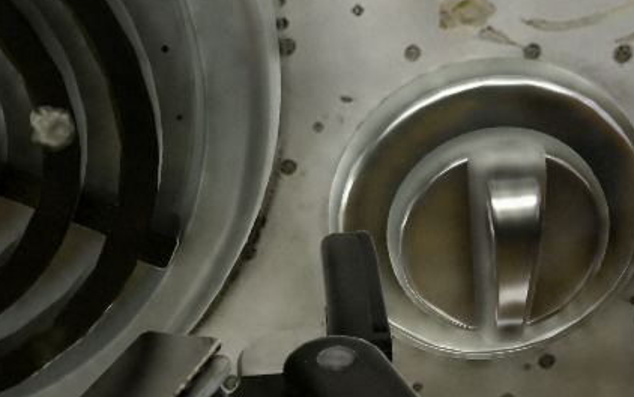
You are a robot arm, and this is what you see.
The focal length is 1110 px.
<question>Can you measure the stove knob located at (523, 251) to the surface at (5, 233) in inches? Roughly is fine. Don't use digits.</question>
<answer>Three inches</answer>
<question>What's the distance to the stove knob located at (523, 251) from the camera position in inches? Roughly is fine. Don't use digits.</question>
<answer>Seven inches</answer>
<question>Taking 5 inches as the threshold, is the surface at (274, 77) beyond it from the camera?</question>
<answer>Yep</answer>
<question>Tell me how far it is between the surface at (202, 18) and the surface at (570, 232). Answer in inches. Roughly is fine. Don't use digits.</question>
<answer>Three inches</answer>
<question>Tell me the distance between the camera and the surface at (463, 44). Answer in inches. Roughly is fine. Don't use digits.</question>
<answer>Seven inches</answer>
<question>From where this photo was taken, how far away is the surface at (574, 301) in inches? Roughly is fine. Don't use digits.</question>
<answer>Seven inches</answer>
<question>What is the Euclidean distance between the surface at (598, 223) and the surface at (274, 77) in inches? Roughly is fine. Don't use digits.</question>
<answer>Two inches</answer>
